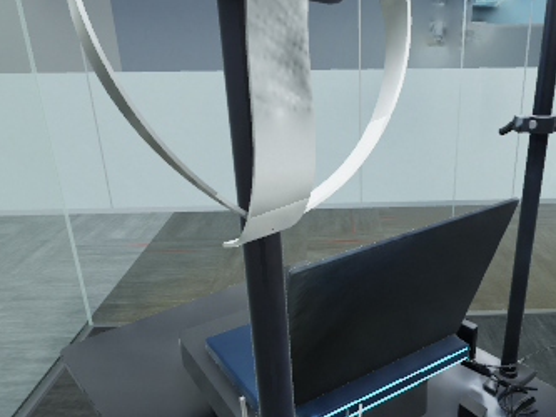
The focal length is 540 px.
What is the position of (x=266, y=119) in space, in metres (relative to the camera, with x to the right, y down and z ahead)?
(-0.004, -0.037, 0.231)

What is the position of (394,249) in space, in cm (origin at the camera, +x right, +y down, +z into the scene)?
(13.6, 4.7, 60.7)

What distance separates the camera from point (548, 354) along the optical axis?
7.036 feet

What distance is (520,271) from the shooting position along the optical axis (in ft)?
2.725

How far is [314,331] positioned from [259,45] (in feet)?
1.453

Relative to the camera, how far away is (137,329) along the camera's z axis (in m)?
1.198

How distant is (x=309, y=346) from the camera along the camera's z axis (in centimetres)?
63.4

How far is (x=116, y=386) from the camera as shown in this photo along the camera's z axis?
40.10 inches

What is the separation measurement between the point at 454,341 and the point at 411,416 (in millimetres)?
135

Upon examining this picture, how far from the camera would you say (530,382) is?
2.935 ft

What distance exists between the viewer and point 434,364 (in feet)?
2.514

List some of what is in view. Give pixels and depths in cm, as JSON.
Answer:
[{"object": "laptop", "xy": [369, 316], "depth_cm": 66.2}]

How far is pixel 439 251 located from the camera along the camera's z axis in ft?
2.157

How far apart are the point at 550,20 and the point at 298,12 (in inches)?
23.75

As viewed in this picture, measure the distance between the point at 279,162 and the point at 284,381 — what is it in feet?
0.799
